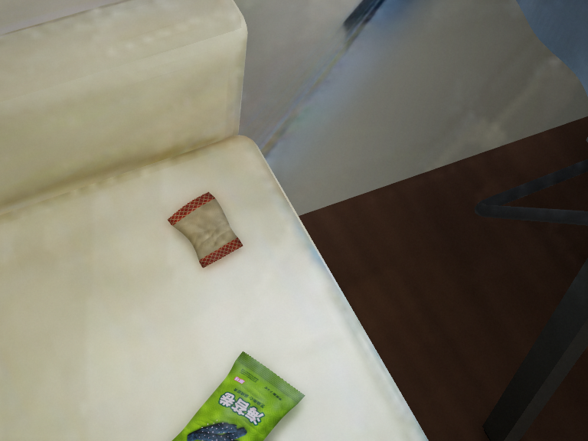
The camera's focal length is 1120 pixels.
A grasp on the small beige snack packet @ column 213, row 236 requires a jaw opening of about 5.0 cm.
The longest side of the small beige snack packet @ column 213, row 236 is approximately 7.6 cm.
